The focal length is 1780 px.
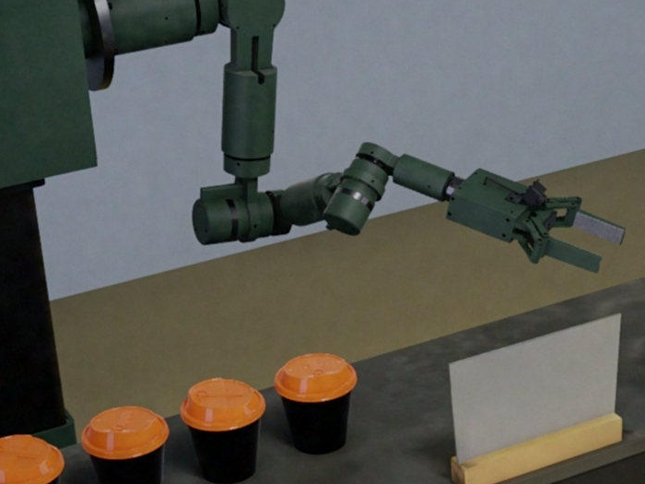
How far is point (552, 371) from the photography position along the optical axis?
196.1 centimetres

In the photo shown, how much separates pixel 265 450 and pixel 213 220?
0.58 metres

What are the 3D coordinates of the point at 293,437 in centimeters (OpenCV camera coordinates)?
(-3.3, 22.4, 204.2)

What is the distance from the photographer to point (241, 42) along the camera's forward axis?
2.50 meters

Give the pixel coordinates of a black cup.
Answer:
(309, 437)

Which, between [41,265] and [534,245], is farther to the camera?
[41,265]

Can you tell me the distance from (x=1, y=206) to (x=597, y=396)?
890 millimetres

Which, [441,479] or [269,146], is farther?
[269,146]

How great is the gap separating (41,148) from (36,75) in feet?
0.34

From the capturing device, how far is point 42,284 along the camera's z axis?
8.206 feet

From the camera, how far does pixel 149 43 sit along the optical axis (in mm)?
2471

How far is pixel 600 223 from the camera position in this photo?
7.591 feet

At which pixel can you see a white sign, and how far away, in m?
[503,425], 1.951 m

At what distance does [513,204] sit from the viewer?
2.30 metres

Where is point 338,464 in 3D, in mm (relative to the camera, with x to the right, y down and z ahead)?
(18, 252, 2013)

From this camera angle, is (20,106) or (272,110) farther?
(272,110)

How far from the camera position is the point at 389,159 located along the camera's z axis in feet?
7.75

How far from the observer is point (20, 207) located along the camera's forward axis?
2.45 meters

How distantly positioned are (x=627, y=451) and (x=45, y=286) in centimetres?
90.3
